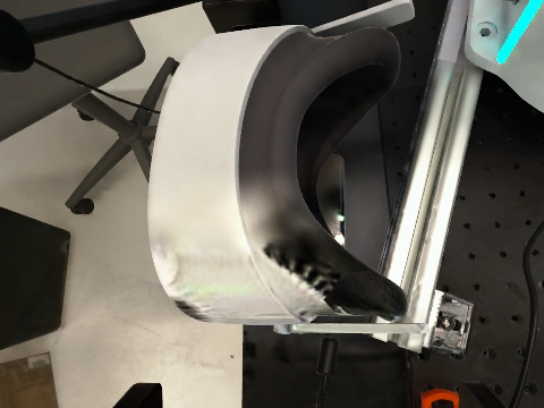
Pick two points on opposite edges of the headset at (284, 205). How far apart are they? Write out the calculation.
Physical size ~ 15.7 cm
Endpoints: (276, 26), (291, 334)
Apparent size = sqrt((291 - 276)**2 + (334 - 26)**2) = 308 px
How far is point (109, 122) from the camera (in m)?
0.895
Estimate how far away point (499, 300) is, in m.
0.263
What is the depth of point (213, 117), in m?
0.154
